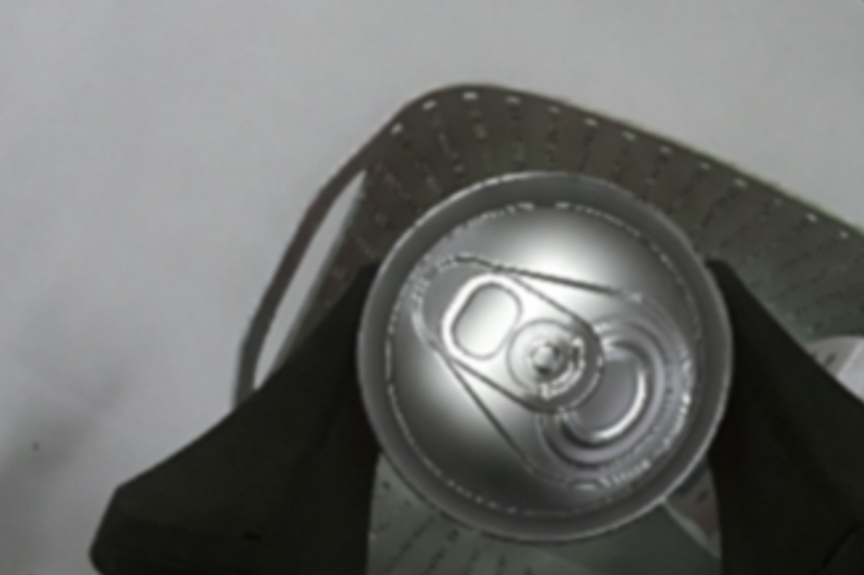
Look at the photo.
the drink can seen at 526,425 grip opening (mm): 54
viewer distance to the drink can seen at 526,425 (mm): 89
